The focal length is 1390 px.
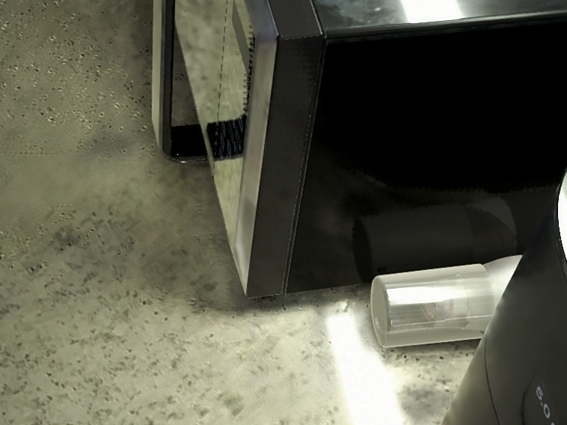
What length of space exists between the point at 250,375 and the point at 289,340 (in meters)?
0.04

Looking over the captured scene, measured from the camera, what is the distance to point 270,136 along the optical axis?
2.710 ft

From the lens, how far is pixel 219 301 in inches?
38.91

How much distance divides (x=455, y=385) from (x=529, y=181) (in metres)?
0.15

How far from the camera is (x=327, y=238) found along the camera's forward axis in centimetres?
92.3

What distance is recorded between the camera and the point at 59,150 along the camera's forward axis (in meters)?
1.06

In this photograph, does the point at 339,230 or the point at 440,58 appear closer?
the point at 440,58

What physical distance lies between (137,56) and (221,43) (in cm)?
24.8

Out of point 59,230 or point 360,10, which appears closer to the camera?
point 360,10

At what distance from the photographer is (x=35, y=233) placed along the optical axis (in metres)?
1.01

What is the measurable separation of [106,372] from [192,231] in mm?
134

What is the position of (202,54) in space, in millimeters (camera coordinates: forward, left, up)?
(973, 57, 110)

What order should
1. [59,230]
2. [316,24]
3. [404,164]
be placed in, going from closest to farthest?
[316,24], [404,164], [59,230]

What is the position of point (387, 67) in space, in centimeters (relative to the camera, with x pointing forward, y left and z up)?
(79.8, -6.0, 8.3)

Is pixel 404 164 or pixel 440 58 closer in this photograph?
pixel 440 58

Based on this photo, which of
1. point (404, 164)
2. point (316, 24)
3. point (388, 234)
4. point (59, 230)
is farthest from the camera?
point (59, 230)

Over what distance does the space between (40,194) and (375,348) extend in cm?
27.4

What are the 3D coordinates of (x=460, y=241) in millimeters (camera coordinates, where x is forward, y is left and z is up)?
(960, -123, -20)

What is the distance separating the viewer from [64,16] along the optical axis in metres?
1.15

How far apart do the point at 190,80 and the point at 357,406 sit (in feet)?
0.92

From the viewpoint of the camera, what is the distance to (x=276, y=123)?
0.82 meters

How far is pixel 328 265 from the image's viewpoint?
3.118 ft

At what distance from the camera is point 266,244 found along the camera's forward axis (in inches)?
35.98
